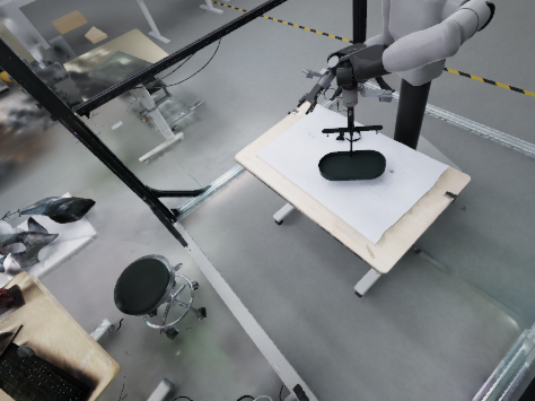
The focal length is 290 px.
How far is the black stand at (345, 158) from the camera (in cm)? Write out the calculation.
Physical size ≈ 28.5 cm
Edges: (321, 158), (384, 158)
Size in pixels = 384 − 321 = 63 px
Distance from the camera = focal length × physical size / size in pixels = 290 × 28.5 / 63 = 131.2 cm
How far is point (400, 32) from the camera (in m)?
1.150
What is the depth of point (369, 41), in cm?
141.4
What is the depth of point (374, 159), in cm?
132.9
